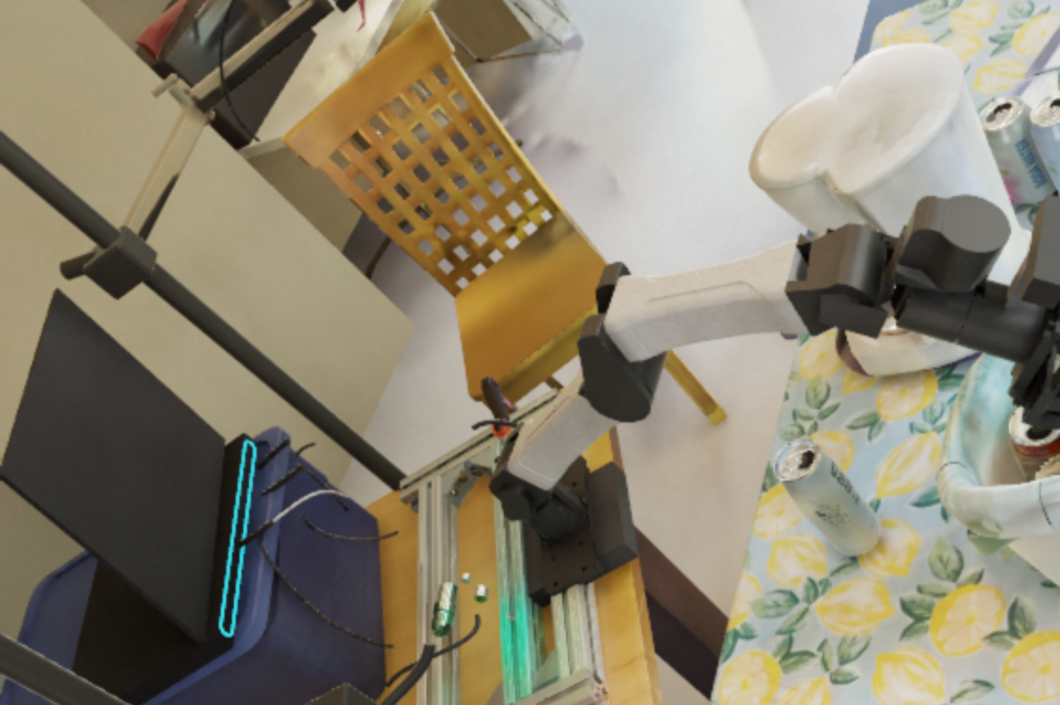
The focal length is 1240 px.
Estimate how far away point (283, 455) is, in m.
1.613
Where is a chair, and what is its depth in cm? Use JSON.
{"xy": [530, 306], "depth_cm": 262.1}
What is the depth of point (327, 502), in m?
1.673
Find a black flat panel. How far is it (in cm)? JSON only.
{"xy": [138, 460], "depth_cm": 148.3}
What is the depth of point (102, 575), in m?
1.643
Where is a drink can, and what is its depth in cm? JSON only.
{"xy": [845, 511], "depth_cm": 126.9}
